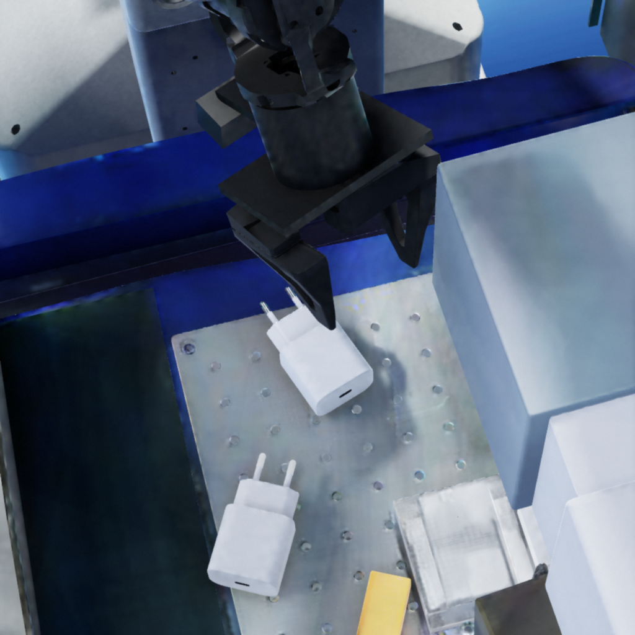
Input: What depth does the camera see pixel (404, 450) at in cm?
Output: roughly 104.8 centimetres
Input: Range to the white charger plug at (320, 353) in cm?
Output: roughly 104.6 centimetres
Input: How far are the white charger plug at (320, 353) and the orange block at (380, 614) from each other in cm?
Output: roughly 15.9 centimetres
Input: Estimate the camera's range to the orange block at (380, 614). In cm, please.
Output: roughly 98.9 centimetres
